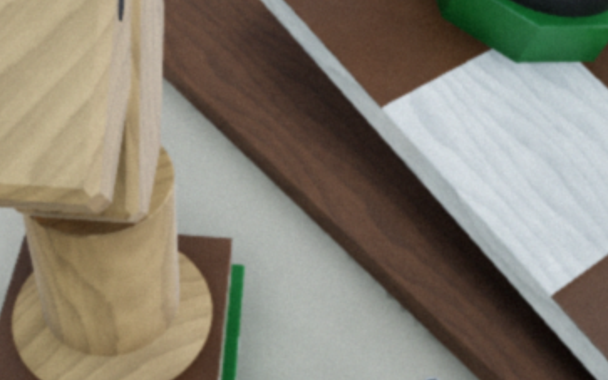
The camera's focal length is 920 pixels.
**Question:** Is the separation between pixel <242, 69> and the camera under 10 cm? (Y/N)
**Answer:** N

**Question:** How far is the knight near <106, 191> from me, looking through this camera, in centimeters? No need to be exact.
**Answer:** 10 cm

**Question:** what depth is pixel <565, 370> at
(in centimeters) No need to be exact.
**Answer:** 19 cm

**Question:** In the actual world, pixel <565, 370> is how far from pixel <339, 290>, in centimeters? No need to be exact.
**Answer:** 5 cm

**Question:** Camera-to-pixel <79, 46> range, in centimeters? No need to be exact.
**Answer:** 10 cm

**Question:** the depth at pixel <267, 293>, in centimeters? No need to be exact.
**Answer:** 20 cm

